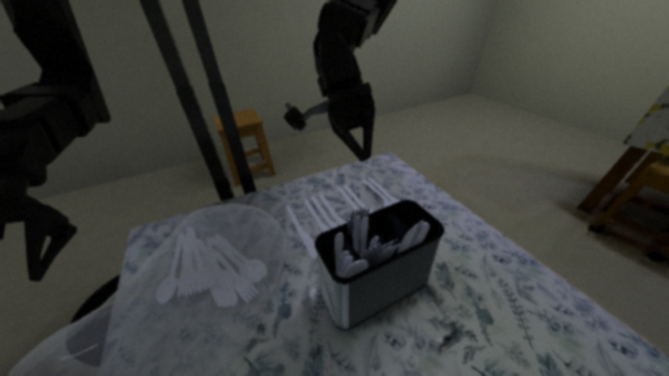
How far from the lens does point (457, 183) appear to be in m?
1.867

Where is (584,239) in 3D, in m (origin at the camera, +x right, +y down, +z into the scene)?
(1.426, 0.294, 1.421)

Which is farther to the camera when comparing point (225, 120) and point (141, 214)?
point (141, 214)

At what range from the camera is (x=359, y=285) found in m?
0.315

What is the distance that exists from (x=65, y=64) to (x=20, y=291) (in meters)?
1.503

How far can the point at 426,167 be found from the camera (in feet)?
6.704

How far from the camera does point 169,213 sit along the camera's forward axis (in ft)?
5.636

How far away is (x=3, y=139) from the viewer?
330 millimetres

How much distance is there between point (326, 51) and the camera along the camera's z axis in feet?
1.242

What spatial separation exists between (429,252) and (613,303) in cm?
144.0

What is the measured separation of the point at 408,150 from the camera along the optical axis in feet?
7.439

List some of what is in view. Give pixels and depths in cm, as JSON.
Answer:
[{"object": "white utensil", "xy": [353, 269], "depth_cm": 31.0}, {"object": "stool", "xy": [659, 178], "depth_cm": 120.3}]

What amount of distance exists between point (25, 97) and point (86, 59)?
0.162m

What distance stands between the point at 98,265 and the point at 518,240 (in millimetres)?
2380

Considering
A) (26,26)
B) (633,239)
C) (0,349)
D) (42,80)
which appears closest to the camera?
(26,26)

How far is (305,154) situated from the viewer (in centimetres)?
227.7

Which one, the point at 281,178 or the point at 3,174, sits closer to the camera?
the point at 3,174

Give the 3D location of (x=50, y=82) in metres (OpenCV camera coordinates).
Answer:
(-0.605, -0.224, 0.531)
